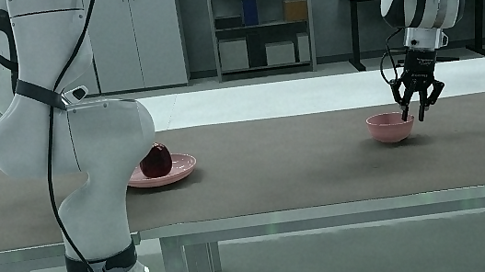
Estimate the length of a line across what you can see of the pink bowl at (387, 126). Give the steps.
True span ≈ 10.8 cm
Edges: (368, 128), (412, 128)
Span in pixels = 412 - 368 = 44 px
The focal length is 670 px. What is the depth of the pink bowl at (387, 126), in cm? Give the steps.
Distance = focal length · true span / span in pixels = 670 · 10.8 / 44 = 164.5 cm
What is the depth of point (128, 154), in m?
1.064
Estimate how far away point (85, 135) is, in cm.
103.0
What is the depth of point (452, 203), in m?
1.394
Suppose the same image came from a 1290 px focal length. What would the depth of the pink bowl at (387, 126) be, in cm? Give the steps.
Distance = focal length · true span / span in pixels = 1290 · 10.8 / 44 = 316.6 cm
